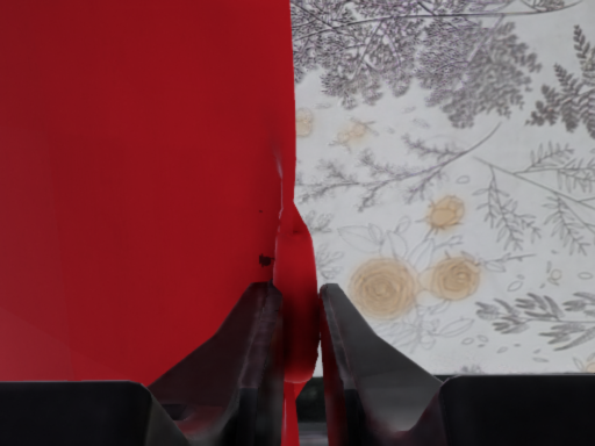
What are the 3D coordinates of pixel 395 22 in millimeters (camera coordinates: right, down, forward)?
(50, -102, 349)

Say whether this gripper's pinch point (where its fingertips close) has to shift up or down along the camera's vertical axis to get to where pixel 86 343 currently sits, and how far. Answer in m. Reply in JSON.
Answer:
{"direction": "down", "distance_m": 0.026}

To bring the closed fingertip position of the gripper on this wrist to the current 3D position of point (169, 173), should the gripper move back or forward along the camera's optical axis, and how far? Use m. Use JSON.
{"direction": "forward", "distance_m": 0.027}

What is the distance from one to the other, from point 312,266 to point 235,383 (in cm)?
5.7

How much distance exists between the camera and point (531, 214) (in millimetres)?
378

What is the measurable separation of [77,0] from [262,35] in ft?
0.219

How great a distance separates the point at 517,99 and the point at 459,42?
1.71 inches

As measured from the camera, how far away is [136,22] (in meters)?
0.166

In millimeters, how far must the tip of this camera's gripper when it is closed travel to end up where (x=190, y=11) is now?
63

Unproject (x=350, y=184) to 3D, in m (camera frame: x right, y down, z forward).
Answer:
(0.029, -0.021, 0.374)

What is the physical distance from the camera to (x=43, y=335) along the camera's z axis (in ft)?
0.775

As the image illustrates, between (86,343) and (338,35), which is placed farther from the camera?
(338,35)

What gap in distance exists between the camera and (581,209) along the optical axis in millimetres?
377

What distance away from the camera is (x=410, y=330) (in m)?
0.400

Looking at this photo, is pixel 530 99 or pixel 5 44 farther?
pixel 530 99

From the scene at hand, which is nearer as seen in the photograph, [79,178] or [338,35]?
[79,178]

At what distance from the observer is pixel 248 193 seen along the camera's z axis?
0.517 ft

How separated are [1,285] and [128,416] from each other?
24.0cm

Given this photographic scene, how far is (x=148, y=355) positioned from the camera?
192mm

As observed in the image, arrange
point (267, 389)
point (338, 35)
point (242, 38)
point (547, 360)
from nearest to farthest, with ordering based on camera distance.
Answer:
1. point (267, 389)
2. point (242, 38)
3. point (338, 35)
4. point (547, 360)

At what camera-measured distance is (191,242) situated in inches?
6.76

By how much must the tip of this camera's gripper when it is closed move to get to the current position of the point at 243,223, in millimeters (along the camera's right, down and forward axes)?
(-12, -11, 15)

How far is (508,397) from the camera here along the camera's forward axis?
0.122 ft

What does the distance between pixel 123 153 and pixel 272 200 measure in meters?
0.052

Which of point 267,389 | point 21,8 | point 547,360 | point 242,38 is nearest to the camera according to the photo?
point 267,389

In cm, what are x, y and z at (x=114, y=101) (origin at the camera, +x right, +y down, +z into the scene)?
(-4.8, -3.2, 18.0)

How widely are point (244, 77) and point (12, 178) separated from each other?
117 mm
